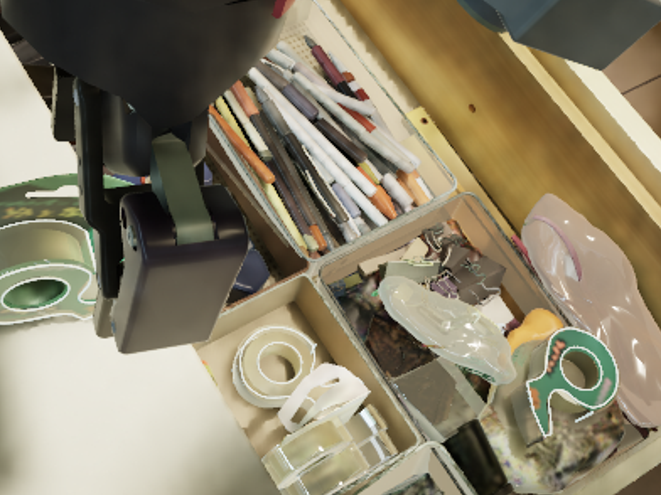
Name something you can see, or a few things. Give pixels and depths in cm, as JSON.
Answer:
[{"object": "pink plastic bag", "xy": [565, 244], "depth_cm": 70.7}, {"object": "white pen", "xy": [257, 74], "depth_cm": 78.4}, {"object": "tape dispenser", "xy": [601, 374], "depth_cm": 67.3}]

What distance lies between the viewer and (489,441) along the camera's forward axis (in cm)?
66.6

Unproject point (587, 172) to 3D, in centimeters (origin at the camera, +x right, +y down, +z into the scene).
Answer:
(18.7, -5.5, 71.0)

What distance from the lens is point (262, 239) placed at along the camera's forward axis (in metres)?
0.756

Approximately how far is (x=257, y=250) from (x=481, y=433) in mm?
224

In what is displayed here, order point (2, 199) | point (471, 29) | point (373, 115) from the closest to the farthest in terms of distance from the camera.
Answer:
point (2, 199), point (471, 29), point (373, 115)

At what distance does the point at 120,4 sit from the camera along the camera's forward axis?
0.195m

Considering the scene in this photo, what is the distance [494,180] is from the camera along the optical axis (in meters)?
0.810

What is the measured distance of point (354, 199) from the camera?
2.481 ft

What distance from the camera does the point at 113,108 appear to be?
0.239 m

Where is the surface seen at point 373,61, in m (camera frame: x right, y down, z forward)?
(0.038, -0.168, 0.865)

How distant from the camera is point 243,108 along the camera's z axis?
2.511ft

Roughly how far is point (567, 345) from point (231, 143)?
29.1cm

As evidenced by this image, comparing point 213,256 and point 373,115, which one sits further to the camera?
point 373,115

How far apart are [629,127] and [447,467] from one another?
10.59 inches

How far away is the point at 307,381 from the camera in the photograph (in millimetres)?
633

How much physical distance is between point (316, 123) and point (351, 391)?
23.9 centimetres

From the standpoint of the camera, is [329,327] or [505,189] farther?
[505,189]
